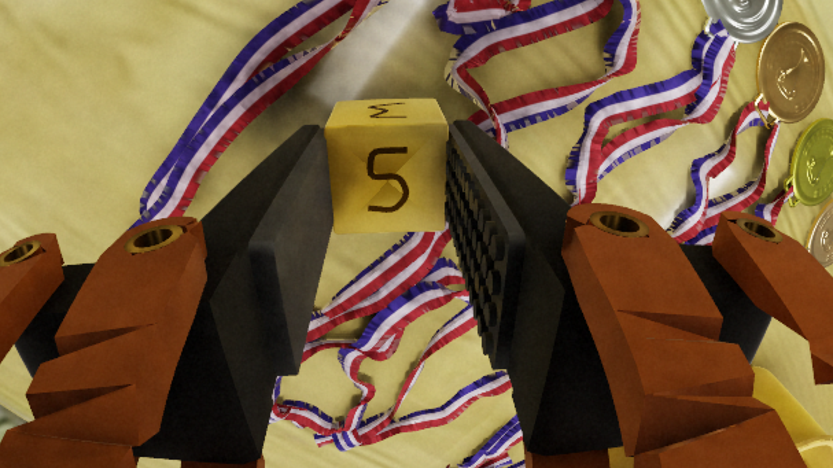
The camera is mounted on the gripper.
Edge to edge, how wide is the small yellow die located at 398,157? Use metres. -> ~0.025m
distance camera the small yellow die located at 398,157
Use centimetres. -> ~9.5cm
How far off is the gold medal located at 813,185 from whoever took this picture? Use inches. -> ~5.0in
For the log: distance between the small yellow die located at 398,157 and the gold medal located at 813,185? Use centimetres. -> ~16.8cm
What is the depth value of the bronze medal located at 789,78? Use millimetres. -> ~104mm
